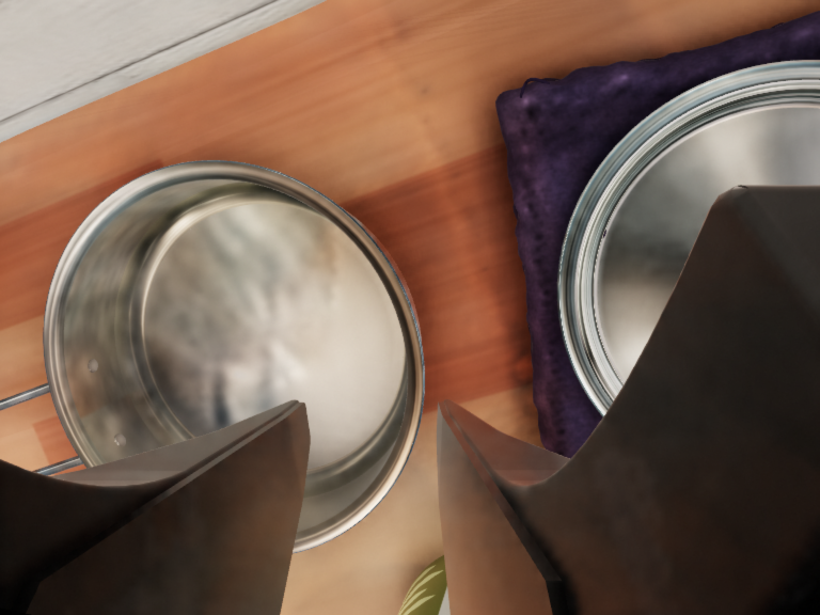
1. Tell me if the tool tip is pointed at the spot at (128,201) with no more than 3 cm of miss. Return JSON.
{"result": false}
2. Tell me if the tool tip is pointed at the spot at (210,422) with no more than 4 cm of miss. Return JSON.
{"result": false}
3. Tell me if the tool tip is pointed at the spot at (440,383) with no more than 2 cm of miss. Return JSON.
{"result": false}
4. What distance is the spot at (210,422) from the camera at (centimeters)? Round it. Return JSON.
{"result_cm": 20}
